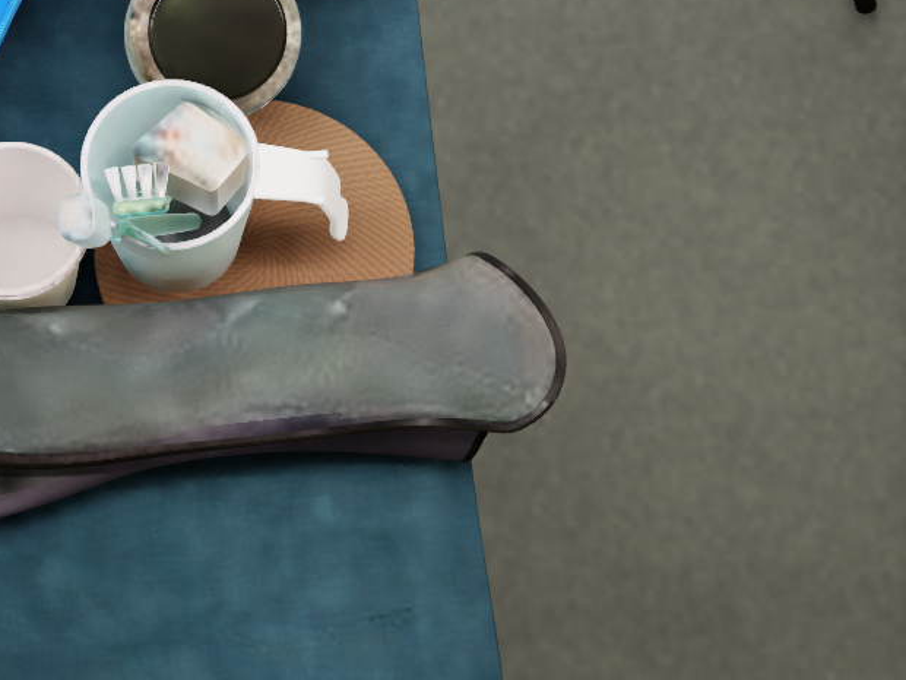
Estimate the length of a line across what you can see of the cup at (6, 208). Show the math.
True span ≈ 7.3 cm
Edge pixels: (6, 141), (6, 295)
Apparent span = 295 - 141 = 154 px
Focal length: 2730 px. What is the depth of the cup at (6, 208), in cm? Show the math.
Depth = focal length × true span / apparent span = 2730 × 7.3 / 154 = 129.4 cm
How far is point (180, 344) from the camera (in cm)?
123.8
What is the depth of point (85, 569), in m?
1.266
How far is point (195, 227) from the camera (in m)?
1.313
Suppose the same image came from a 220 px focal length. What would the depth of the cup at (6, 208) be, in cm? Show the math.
Depth = focal length × true span / apparent span = 220 × 7.3 / 154 = 10.4 cm
